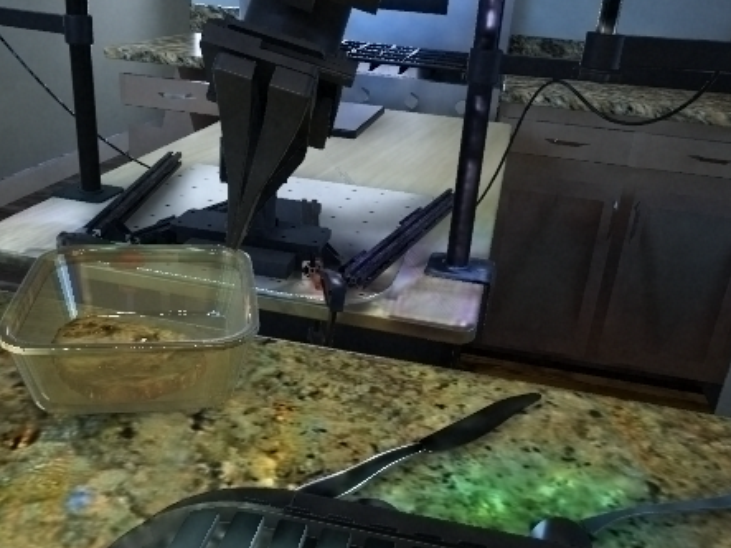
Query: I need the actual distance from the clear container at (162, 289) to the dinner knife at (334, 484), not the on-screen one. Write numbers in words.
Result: two hundred forty-eight millimetres
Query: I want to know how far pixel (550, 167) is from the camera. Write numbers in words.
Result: one thousand nine hundred ninety-nine millimetres
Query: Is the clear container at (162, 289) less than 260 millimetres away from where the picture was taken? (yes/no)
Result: no
